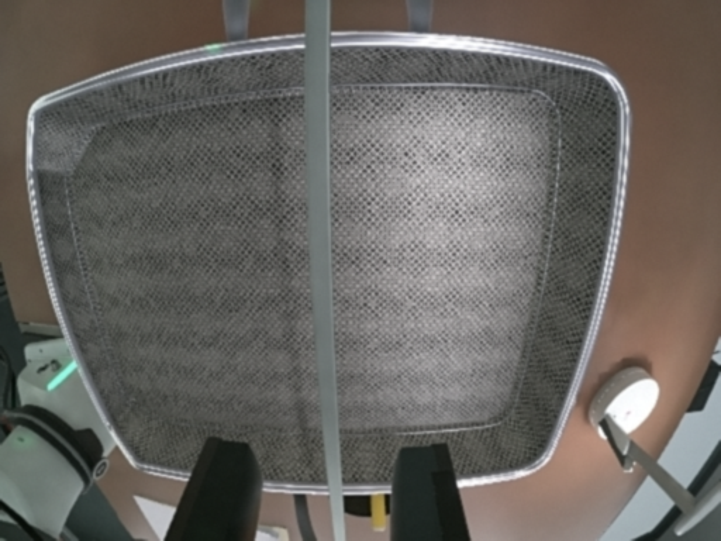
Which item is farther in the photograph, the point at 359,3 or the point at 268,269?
the point at 359,3

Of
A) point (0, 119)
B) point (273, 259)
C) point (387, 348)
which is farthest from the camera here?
point (0, 119)

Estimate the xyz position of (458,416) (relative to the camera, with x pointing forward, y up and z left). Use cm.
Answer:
(25.2, -11.2, -7.5)

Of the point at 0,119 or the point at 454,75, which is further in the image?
the point at 0,119

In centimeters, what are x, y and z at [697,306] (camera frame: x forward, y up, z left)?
(36.8, -5.4, -50.6)

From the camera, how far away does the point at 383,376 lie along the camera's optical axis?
0.782 feet

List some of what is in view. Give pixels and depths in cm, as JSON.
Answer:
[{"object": "yellow pen", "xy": [380, 516], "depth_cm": 33.2}, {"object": "silver mesh desk tray", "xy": [237, 226], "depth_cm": 20.2}, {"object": "white desk lamp", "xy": [634, 400], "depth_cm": 37.7}]

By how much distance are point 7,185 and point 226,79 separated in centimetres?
43.7

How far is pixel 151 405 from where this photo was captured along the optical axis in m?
0.253

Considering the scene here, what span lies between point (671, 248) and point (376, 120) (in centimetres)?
42.2

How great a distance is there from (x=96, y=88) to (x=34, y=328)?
471 mm

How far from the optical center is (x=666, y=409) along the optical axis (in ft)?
1.437

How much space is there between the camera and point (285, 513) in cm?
49.7

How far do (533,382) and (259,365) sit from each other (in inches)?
7.56

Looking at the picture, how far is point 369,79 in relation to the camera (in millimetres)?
166

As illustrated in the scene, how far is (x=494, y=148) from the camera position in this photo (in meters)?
0.187

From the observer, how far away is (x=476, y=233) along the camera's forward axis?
0.204 metres

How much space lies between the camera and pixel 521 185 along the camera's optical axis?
0.635 ft
